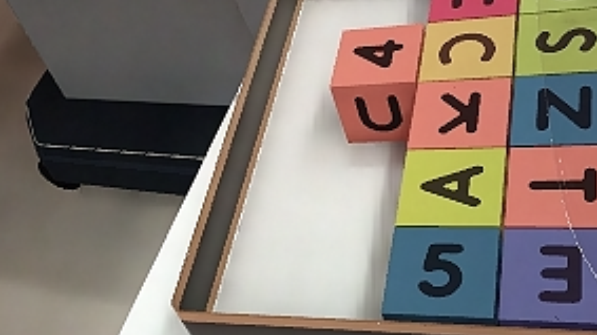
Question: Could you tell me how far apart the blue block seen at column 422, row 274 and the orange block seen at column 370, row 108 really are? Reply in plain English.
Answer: In the real scene, the blue block seen at column 422, row 274 and the orange block seen at column 370, row 108 are separated by 13.9 cm, point to point.

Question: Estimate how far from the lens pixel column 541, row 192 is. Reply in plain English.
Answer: The distance between the lens and pixel column 541, row 192 is 45.5 cm.

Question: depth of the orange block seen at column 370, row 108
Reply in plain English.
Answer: Looking through the camera, the orange block seen at column 370, row 108 is about 54.9 cm away.

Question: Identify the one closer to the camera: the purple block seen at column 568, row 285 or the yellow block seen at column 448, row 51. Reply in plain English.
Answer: Measured from the camera, the closer of the purple block seen at column 568, row 285 and the yellow block seen at column 448, row 51 is the purple block.

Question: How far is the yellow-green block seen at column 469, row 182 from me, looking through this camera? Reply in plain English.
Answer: The yellow-green block seen at column 469, row 182 appears at a camera distance of 46.9 cm.

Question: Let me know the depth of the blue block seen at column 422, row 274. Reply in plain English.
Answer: The distance from the camera to the blue block seen at column 422, row 274 is 44.0 cm.

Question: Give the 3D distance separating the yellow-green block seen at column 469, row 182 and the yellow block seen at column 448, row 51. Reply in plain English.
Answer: As the crow flies, the yellow-green block seen at column 469, row 182 to the yellow block seen at column 448, row 51 is 9.8 cm.

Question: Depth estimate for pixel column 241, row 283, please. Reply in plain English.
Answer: The photo places pixel column 241, row 283 at a depth of 52.6 cm.

